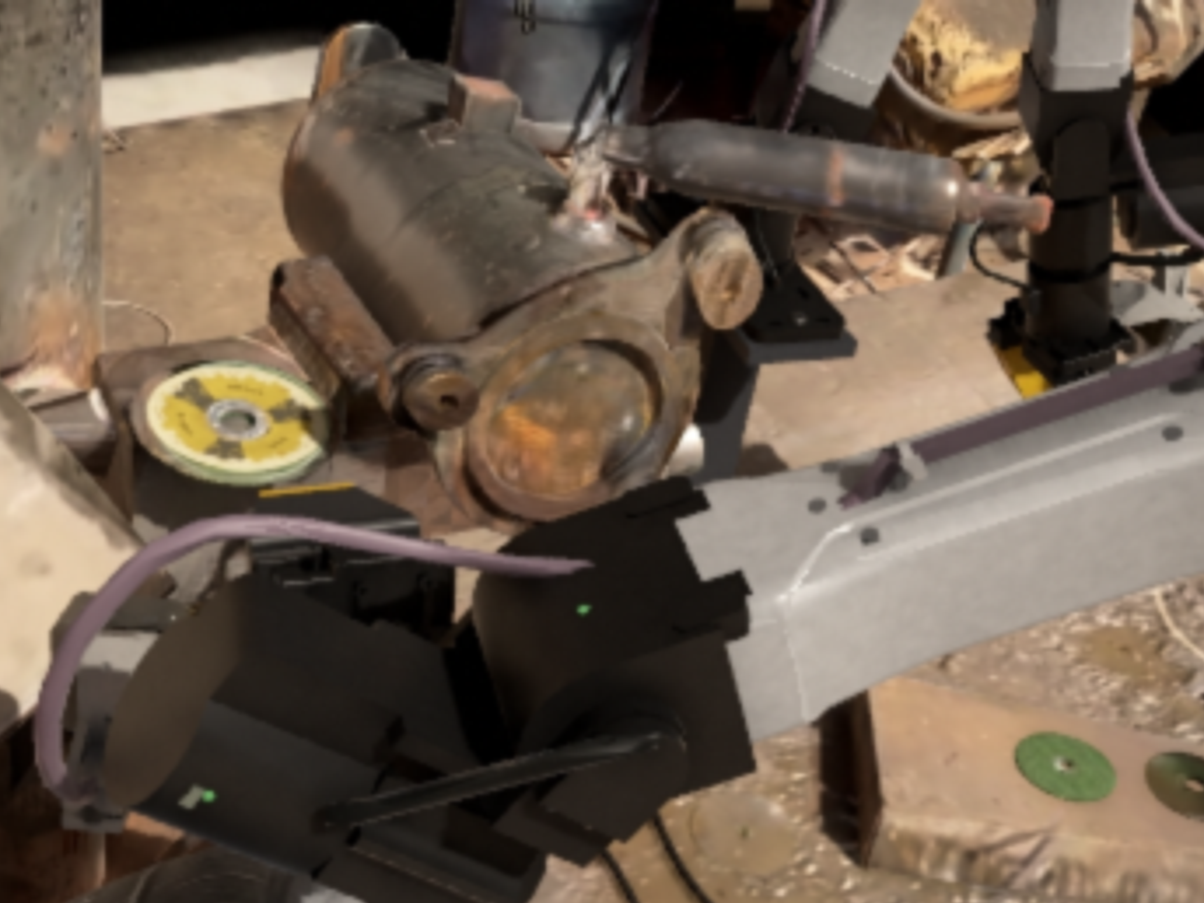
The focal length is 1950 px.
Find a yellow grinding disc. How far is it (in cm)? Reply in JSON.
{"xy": [278, 400], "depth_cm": 81.3}
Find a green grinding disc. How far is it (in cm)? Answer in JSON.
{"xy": [1041, 775], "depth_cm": 144.0}
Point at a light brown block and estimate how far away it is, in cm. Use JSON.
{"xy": [904, 733], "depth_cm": 146.6}
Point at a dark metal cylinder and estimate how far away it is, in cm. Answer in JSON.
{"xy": [400, 194], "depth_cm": 83.8}
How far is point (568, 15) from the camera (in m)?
2.460
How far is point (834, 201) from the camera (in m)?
0.742
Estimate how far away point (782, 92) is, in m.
1.266
